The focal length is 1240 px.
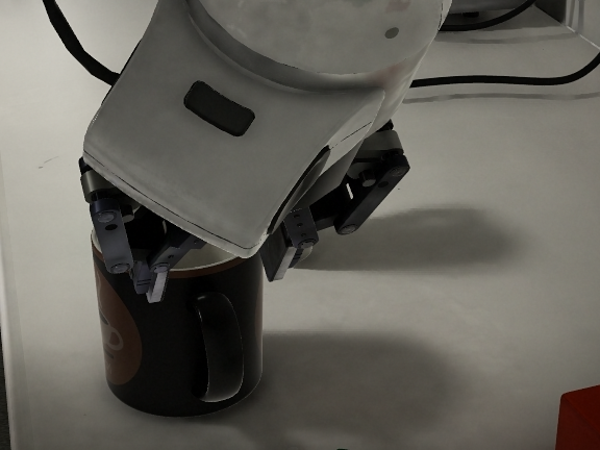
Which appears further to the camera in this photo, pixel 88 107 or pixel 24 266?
pixel 88 107

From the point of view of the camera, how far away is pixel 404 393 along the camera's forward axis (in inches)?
26.61

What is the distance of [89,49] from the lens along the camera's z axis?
1.193 meters

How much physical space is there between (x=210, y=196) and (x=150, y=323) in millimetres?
266

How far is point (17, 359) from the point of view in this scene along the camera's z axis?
0.704 m

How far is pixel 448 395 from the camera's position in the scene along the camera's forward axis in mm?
674

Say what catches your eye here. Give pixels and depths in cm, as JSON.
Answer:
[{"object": "black power cable", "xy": [430, 81], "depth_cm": 106.3}]

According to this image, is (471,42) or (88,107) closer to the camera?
(88,107)

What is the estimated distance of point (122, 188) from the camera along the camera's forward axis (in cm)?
38.1

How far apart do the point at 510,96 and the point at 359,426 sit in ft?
1.653

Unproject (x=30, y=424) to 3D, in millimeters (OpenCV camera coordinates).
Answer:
(-142, 105, 649)

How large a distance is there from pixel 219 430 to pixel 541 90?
56.0cm

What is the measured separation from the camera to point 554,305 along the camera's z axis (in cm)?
76.0

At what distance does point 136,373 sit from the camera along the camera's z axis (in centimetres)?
64.5

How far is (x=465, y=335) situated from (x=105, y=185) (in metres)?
0.316

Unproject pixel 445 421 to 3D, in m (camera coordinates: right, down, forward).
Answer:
(0.076, 0.103, 0.653)

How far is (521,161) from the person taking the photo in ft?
3.125

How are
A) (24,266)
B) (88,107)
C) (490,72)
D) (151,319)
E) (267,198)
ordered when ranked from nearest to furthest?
1. (267,198)
2. (151,319)
3. (24,266)
4. (88,107)
5. (490,72)
